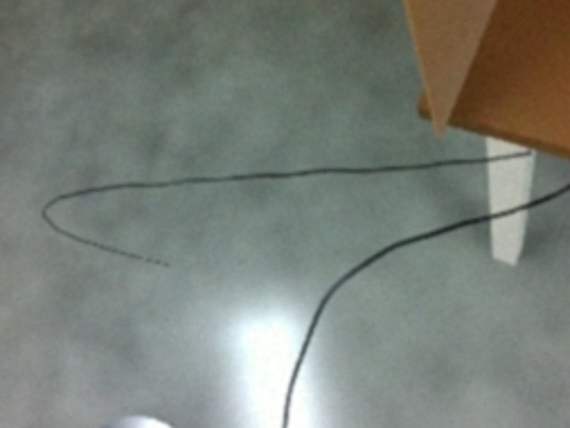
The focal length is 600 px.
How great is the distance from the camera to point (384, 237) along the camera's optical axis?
1.27 metres

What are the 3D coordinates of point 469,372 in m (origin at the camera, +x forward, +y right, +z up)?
(1.149, 0.347, -0.296)

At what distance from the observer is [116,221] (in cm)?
150.1

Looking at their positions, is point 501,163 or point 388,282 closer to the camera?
point 501,163

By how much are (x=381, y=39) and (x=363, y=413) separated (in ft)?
2.73

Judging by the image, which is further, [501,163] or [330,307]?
[330,307]

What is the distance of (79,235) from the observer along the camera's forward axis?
1524 millimetres

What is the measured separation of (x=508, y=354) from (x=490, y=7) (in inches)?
31.14

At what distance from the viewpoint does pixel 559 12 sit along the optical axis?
519 millimetres

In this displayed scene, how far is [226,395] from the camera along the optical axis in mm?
1290

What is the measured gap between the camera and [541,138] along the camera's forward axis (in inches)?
19.47

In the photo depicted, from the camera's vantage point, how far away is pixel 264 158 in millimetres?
1417

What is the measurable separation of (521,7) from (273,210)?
89.2 cm

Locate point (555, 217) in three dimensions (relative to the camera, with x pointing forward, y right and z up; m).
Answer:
(1.173, 0.529, -0.005)

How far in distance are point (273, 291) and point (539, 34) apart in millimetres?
898

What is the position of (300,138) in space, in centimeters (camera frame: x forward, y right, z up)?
(140.1, 3.7, 17.8)

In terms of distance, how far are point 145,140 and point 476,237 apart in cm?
84.7

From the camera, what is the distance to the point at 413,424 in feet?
3.80

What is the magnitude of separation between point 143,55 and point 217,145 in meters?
0.38

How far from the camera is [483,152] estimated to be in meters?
1.25
